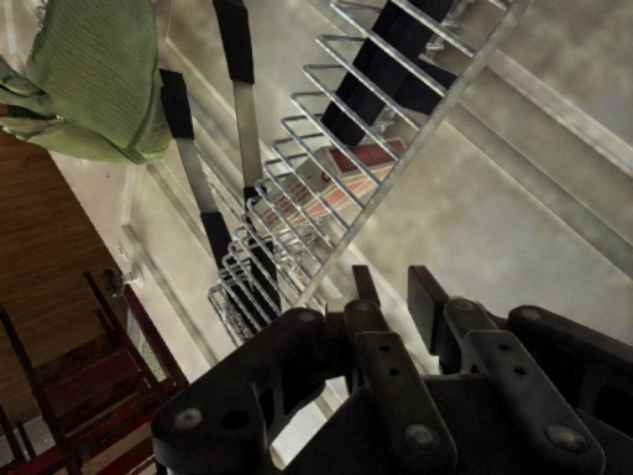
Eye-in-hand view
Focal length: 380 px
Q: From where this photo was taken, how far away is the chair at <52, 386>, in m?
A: It's about 1.60m away.
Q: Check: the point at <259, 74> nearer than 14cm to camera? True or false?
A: False
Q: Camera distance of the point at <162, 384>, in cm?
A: Its depth is about 181cm.
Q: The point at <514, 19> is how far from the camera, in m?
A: Around 0.10m.
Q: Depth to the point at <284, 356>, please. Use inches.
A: Maybe 4in.
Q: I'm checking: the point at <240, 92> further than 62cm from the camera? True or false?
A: False
